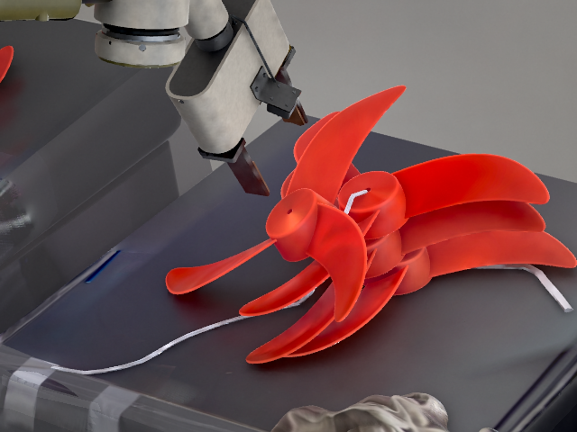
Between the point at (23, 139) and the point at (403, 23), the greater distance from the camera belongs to the point at (403, 23).
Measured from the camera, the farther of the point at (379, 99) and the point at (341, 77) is the point at (341, 77).
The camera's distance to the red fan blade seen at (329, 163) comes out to eight feet.
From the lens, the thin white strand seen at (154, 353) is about eight feet away.
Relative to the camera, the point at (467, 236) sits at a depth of eight feet.
